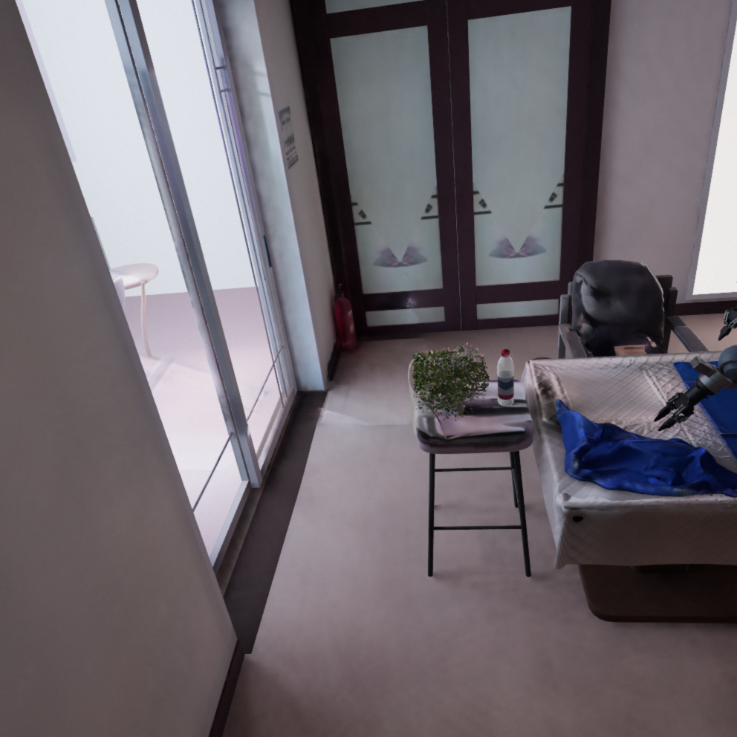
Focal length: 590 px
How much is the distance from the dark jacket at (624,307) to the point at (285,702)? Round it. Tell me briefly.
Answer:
The distance is about 2.2 meters.
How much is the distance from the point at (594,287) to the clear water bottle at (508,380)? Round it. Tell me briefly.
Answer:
The distance is about 0.9 meters.
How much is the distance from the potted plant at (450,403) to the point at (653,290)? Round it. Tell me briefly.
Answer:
The distance is about 1.3 meters.
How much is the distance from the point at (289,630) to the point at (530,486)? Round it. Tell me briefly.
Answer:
The distance is about 1.3 meters.
